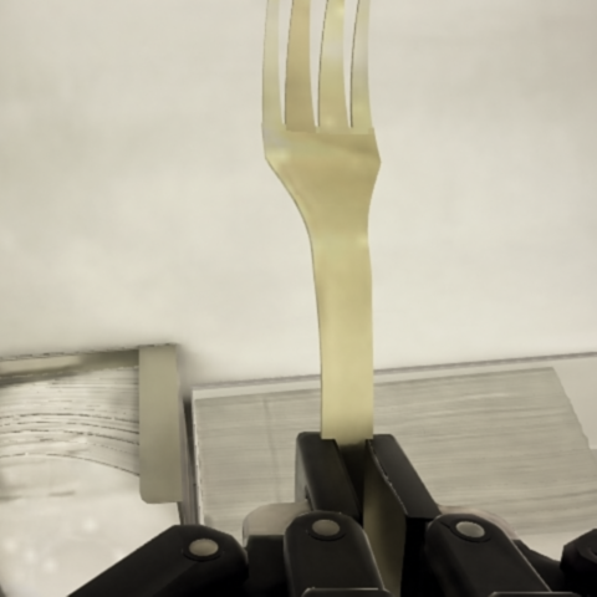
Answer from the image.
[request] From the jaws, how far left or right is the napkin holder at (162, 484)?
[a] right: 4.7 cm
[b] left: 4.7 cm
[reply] b
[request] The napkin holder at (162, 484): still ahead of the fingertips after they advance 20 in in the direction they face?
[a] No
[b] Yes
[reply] a
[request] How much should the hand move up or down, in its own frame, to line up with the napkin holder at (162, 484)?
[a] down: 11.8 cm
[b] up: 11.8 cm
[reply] a
